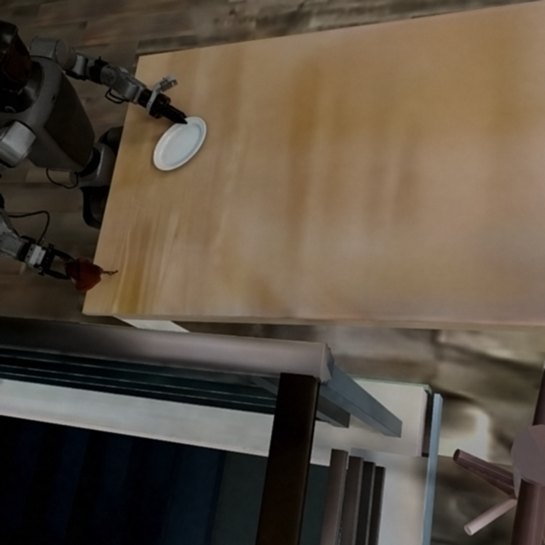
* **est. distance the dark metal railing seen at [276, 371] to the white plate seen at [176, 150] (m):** 0.8
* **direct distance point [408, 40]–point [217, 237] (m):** 0.7
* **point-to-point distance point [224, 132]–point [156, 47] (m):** 1.5
